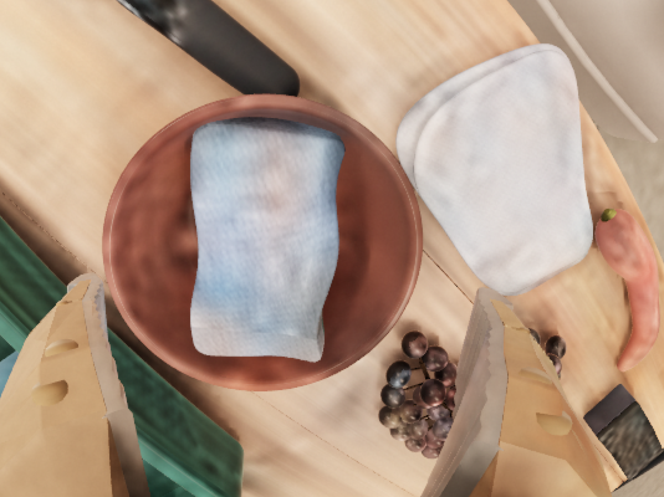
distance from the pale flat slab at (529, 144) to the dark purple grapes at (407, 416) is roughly 20.0 centimetres
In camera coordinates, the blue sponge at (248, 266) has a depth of 20.5 centimetres.
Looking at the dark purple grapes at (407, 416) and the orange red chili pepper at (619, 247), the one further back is the dark purple grapes.
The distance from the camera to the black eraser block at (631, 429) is 33.3 centimetres.
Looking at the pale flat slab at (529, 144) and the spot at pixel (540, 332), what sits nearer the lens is the pale flat slab at (529, 144).
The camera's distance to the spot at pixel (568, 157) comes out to 25.7 centimetres.
